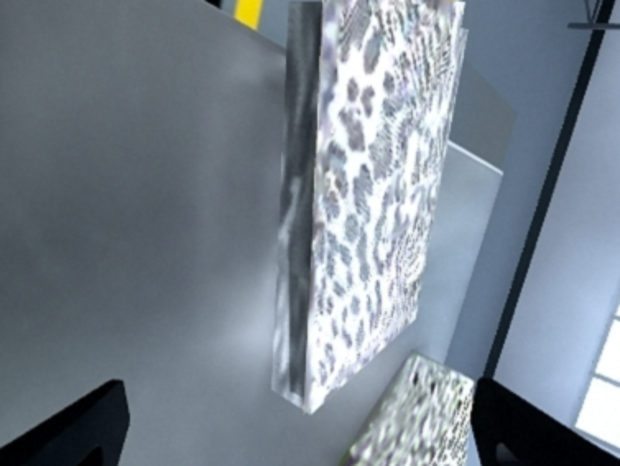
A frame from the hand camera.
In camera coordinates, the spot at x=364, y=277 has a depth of 0.23 meters.
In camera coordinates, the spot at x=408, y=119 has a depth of 0.22 meters.
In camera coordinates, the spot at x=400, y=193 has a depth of 0.24 meters.
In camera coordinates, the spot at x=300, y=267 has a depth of 0.21 meters.
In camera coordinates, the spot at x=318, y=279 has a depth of 0.20 meters.
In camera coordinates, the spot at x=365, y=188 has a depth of 0.21 meters.
